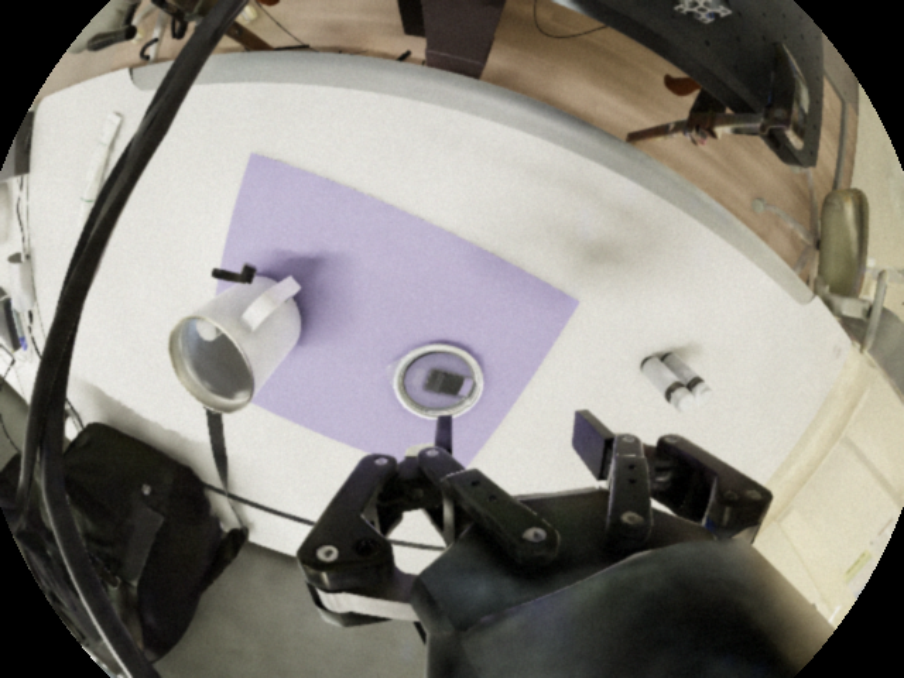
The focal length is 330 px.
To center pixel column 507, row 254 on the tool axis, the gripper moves 0.02 m to the right and 0.10 m up.
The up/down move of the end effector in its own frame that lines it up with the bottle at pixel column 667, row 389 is 0.02 m down.
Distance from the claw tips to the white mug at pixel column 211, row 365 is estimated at 0.26 m.
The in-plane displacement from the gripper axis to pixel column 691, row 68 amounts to 0.14 m to the right and 0.24 m up.
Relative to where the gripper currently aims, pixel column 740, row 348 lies 0.35 m to the right and 0.01 m up.
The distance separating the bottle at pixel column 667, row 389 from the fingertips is 0.20 m.
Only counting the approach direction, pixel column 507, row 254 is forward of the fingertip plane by 0.12 m.
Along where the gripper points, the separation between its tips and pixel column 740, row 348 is 0.16 m.
